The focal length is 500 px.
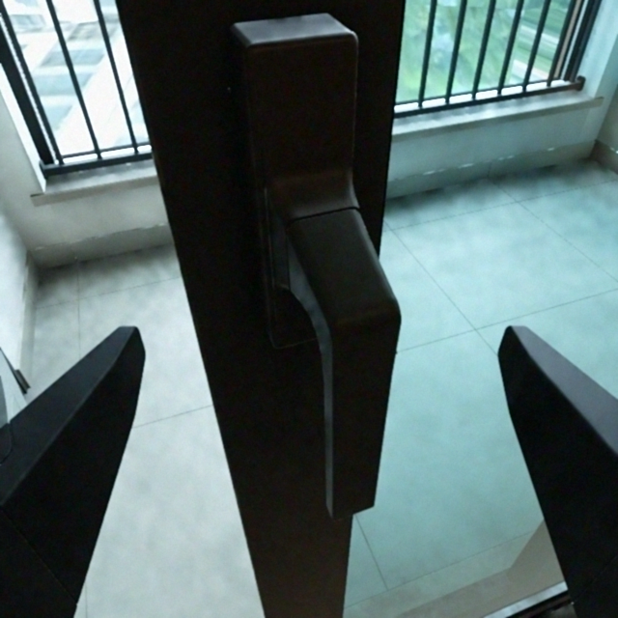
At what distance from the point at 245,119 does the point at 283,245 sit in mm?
36

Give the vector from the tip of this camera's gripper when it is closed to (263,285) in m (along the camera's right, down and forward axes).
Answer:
(-0.020, -0.016, 0.058)

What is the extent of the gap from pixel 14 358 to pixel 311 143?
1.528m

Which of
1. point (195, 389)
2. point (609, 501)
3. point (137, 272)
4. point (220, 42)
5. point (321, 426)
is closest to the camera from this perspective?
point (609, 501)

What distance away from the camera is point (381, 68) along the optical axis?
6.06 inches

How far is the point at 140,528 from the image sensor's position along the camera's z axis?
1153mm

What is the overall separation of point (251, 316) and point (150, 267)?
5.765ft

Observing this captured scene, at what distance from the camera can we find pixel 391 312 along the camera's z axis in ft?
0.426

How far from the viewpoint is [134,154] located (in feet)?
5.911

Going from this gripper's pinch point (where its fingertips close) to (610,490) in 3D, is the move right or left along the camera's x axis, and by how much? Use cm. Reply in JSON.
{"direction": "right", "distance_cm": 4.7}

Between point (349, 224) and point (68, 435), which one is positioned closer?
point (68, 435)

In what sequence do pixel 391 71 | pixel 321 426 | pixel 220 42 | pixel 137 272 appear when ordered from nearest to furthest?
pixel 220 42 < pixel 391 71 < pixel 321 426 < pixel 137 272

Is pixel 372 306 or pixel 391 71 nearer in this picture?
pixel 372 306

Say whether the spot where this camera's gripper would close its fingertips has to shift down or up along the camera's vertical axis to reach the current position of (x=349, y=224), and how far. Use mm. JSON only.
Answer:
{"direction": "up", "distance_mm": 31}

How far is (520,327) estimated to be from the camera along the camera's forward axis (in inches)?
4.51

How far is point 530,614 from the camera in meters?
0.958

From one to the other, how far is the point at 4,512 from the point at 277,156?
0.103 metres

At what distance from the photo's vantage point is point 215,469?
125.9 centimetres

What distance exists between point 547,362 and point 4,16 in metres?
1.822

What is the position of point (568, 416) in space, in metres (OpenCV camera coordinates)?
(0.048, 0.020, 0.093)

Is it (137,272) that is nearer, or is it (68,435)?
(68,435)

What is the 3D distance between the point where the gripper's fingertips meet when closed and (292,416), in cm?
14.7

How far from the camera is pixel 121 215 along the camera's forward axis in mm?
1843

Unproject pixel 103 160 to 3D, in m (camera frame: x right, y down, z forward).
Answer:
(-0.727, -0.525, 1.776)

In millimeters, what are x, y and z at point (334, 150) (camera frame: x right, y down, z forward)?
(7, -45, 143)

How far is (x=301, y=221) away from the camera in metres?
0.140

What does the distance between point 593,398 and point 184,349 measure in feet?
5.035
